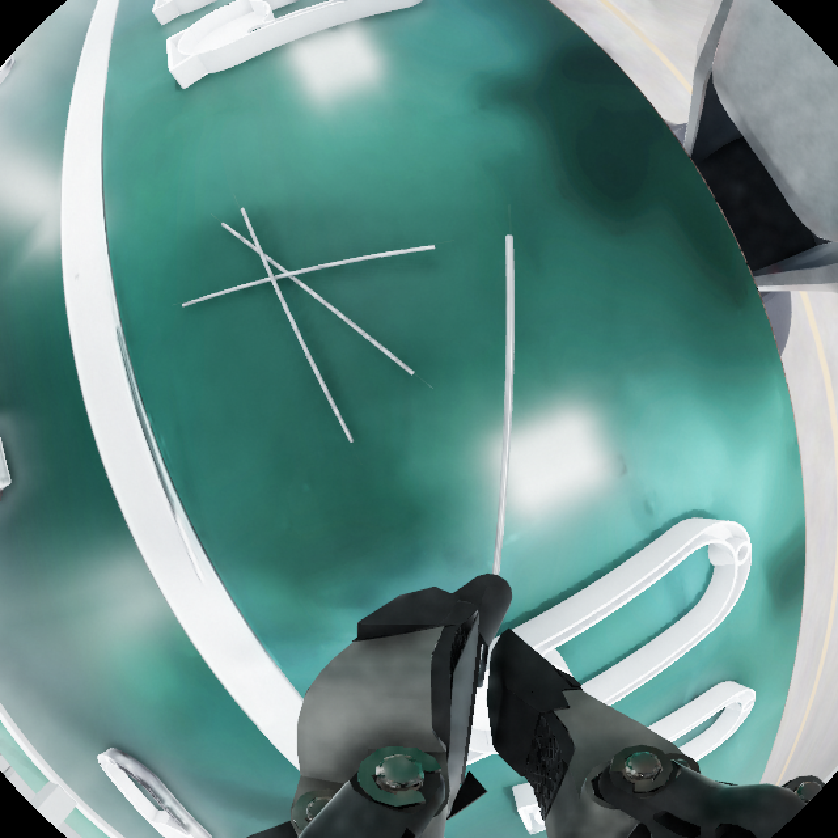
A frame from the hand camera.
Give the lateral move that would center the gripper on the white rail near (204, 612). I need it in inches.
=> 4.4in to the left.
How deep is the white rail near (204, 612) relative to the fingertips, in the gripper's pointing direction in inches?
=> Roughly 2.1in.
